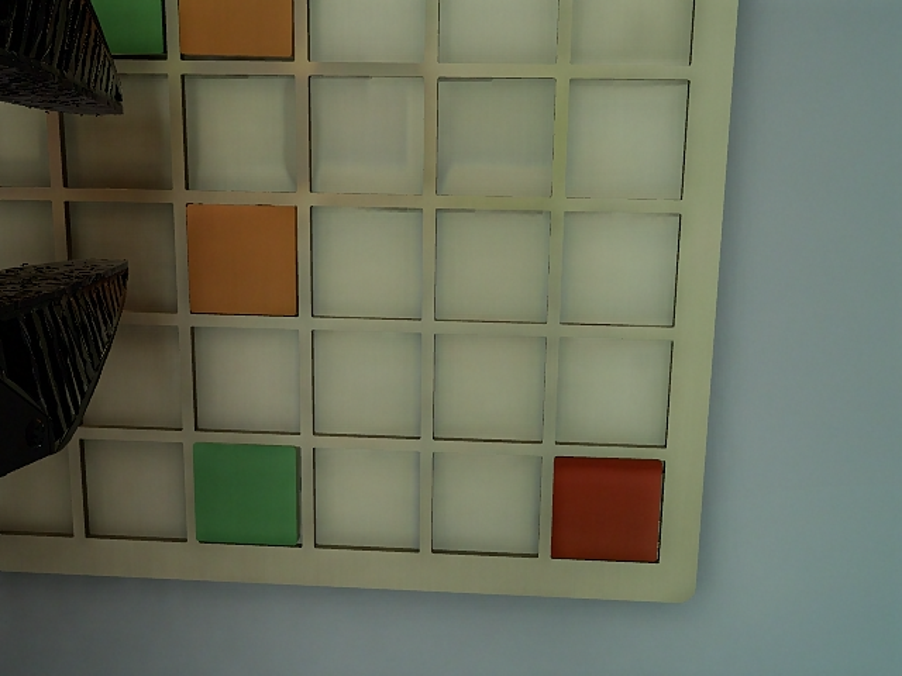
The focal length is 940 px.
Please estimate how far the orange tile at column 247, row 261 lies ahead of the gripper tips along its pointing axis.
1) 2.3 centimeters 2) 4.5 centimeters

1)

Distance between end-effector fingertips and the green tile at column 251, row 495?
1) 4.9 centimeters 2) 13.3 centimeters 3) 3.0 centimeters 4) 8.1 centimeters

4)

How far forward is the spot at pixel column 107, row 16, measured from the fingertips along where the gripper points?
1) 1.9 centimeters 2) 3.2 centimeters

1)

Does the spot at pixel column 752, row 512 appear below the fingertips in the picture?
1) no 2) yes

2)

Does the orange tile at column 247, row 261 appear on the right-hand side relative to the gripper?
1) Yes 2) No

1)

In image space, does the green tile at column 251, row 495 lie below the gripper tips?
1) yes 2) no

1)

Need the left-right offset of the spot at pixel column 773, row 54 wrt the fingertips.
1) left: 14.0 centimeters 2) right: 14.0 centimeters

2)

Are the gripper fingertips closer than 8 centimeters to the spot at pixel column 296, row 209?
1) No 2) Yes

2)

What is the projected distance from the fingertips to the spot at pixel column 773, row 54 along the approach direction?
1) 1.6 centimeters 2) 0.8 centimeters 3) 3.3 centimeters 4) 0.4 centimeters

3)

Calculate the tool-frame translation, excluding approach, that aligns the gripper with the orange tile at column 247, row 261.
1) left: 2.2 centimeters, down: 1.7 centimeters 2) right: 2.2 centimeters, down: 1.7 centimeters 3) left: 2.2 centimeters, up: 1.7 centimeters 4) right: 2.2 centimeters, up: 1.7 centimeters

2)

